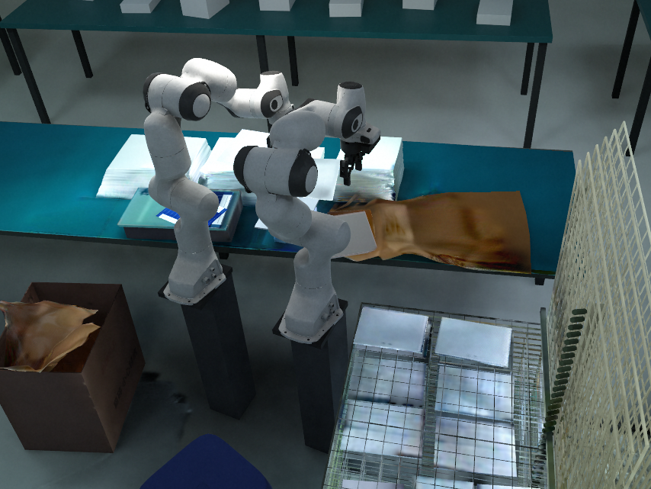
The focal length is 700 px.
Who's farther from the camera here, the spot at <210, 397> or the white sheet at pixel <378, 328>?
spot at <210, 397>
What's the distance between the pale green rectangular block at pixel <142, 206> and the wire rack at pixel <547, 383> in feet? Leave out the unit.
5.1
Which one is more distant from the lens: the pale green rectangular block at pixel <142, 206> or the wire rack at pixel <547, 383>?
pale green rectangular block
Give me the depth of the brown wavy sheet at pixel <456, 230>. [feet] Leave out the unit.
8.3
distance camera the brown cardboard box at pixel <62, 416>
[feet] Leave out the unit.
8.6
How far is the crumpled brown paper at pixel <46, 329> from where the picture was taken in feet? Leave out the unit.
8.7
